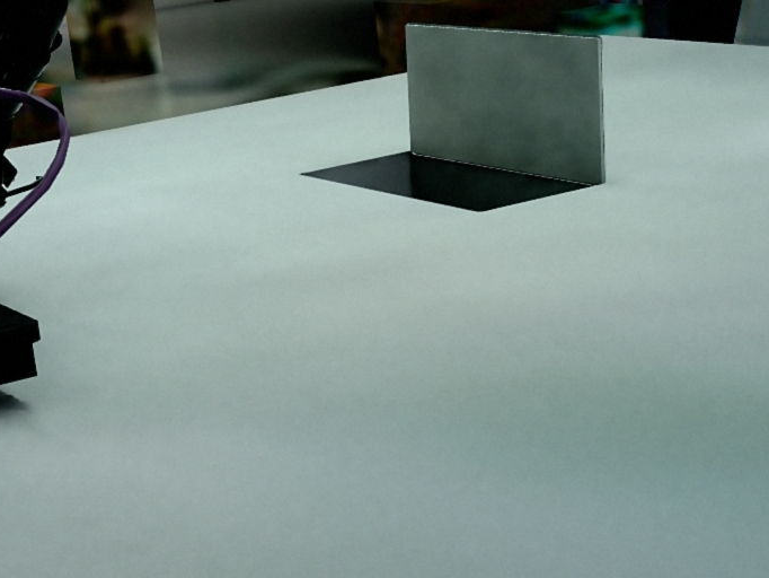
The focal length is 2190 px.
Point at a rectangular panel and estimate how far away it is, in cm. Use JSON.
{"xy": [544, 80], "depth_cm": 168.5}
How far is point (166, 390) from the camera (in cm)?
119.7
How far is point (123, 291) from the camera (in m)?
1.46
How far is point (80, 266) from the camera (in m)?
1.56
